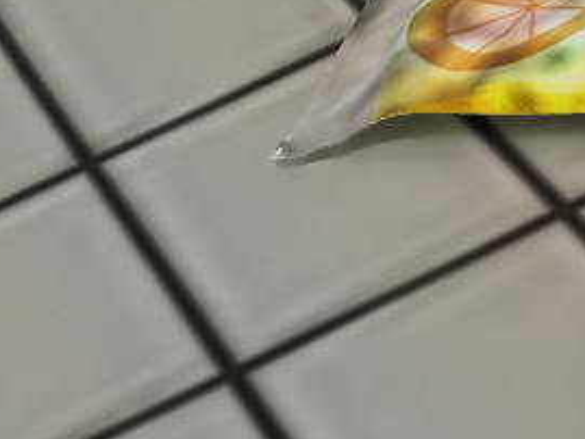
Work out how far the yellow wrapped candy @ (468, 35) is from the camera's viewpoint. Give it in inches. 11.7
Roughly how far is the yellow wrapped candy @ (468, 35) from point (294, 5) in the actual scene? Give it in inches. 1.4
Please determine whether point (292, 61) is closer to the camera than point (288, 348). nope
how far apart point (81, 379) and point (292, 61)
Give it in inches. 2.2
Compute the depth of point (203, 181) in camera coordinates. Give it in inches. 11.9
